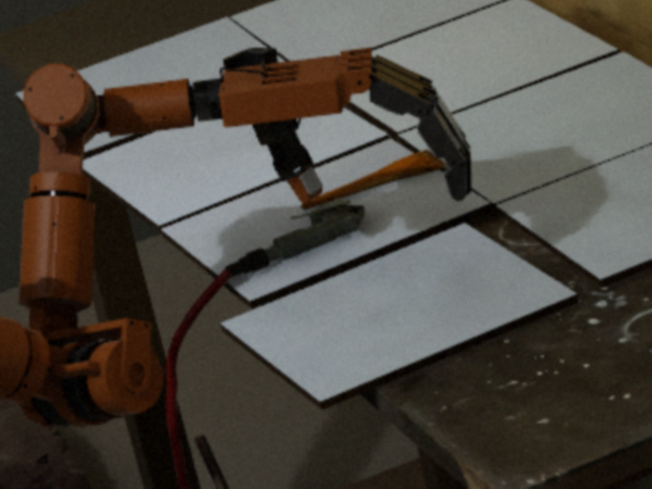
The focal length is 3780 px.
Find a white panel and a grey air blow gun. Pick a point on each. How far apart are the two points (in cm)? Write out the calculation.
White panel: at (416, 293), depth ≈ 391.8 cm
Grey air blow gun: at (295, 242), depth ≈ 406.6 cm
Gap across the image ≈ 13.0 cm
Depth gap = 406.6 - 391.8 = 14.8 cm
Total distance = sqrt(gap across the image^2 + depth gap^2) = sqrt(13.0^2 + 14.8^2) = 19.7 cm
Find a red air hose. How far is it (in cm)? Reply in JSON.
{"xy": [215, 286], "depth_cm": 404.6}
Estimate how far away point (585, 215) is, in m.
4.00
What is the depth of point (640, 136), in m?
4.15
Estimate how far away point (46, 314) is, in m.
3.83
